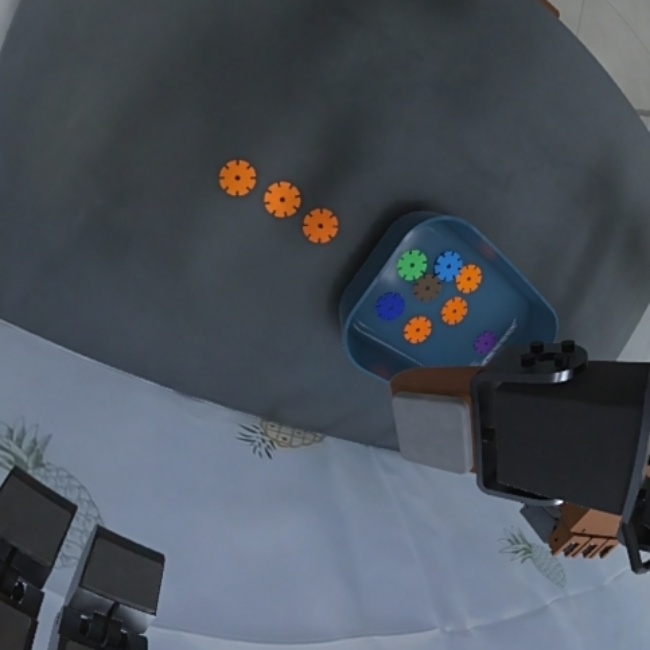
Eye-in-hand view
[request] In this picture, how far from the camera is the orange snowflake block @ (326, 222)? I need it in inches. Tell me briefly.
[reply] Looking through the camera, the orange snowflake block @ (326, 222) is about 12.1 inches away.
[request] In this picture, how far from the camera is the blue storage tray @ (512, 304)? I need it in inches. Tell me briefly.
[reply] Looking through the camera, the blue storage tray @ (512, 304) is about 14.9 inches away.
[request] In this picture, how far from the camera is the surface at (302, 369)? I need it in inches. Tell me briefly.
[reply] Looking through the camera, the surface at (302, 369) is about 15.0 inches away.
